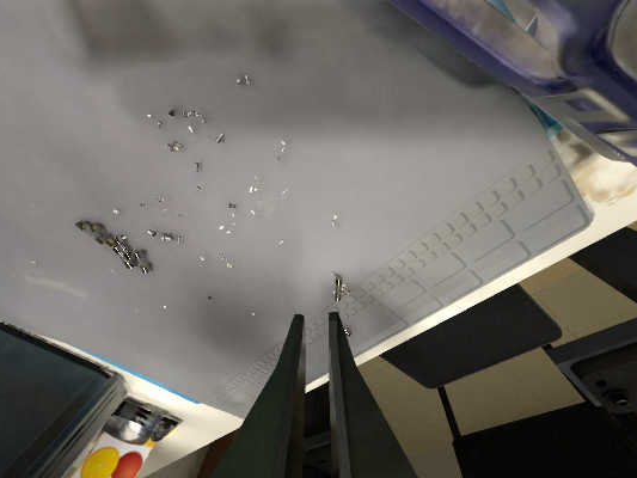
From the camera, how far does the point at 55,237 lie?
0.170 metres

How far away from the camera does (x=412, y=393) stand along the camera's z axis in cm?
162.4

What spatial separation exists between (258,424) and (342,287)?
0.346ft

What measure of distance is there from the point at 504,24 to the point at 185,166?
0.505 feet

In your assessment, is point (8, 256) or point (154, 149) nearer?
point (154, 149)

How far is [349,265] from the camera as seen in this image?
15.9 centimetres

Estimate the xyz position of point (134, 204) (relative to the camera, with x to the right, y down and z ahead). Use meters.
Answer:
(-0.125, -0.023, 0.155)

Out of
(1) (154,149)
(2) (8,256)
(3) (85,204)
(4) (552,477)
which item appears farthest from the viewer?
(4) (552,477)

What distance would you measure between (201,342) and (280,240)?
152 mm

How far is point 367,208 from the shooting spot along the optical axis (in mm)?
137

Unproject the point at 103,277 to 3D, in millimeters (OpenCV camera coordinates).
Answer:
(-180, 33, 192)

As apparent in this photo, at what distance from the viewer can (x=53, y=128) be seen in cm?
13.1

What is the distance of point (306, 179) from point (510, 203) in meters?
0.117

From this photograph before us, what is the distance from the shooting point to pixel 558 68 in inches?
2.64

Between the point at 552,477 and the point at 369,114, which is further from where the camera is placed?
the point at 552,477

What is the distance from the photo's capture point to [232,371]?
0.800ft

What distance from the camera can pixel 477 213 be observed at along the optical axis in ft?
0.426
